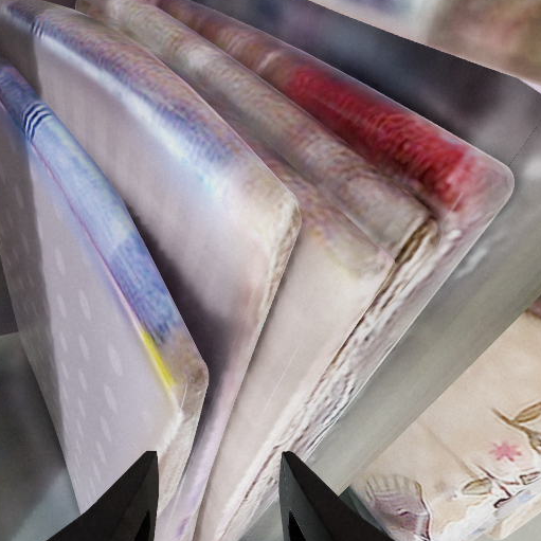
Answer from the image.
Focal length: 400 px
Prompt: The point at (197, 162) vs the point at (299, 55), which is nearer the lens?
Response: point at (197, 162)

Prompt: Compute the depth of the point at (255, 131) in camera coordinates. Use centimetres. Just the number.
Response: 15.5

Prompt: Guess how far the point at (309, 255) is from the lens. Use centimetres. Just the number.
Response: 12.4

Prompt: Is the point at (64, 343) at less than 10 centimeters from the camera? Write 1 for yes and 0 for no.
Response: 0

Prompt: Check whether the point at (362, 206) lies at a greater depth than the point at (251, 416). Write 1 for yes and 0 for no.
Response: 0

